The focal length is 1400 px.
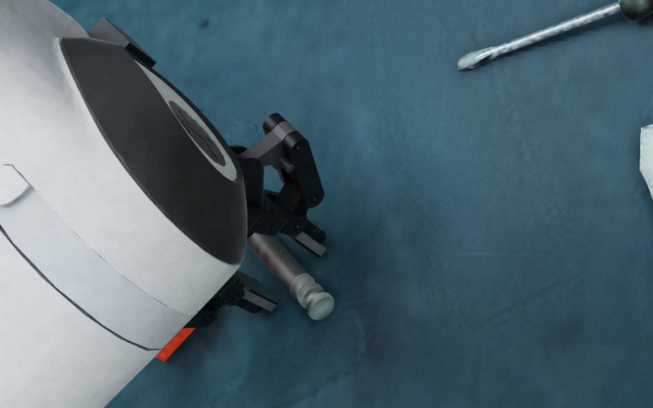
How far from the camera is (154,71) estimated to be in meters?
0.563

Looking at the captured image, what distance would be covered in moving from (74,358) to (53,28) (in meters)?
0.133

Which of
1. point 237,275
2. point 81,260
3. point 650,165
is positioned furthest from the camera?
point 237,275

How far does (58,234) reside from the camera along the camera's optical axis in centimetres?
48.7

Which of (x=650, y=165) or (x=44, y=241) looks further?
(x=650, y=165)

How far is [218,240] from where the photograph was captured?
0.505 metres

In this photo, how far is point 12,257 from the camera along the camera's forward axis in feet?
1.605

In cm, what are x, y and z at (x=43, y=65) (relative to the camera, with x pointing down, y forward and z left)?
(-5.1, 51.1, 10.3)

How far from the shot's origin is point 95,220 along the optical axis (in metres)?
0.485

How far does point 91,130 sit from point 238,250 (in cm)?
7.2

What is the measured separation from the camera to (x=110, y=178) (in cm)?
48.5

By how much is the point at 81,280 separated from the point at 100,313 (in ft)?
0.047

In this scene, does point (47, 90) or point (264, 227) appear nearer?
point (47, 90)

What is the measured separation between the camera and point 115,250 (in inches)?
19.19

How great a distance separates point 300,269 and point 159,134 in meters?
0.309

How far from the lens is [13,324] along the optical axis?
0.490 meters

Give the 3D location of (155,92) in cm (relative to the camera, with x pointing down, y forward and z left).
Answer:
(-4.1, 51.1, 6.3)

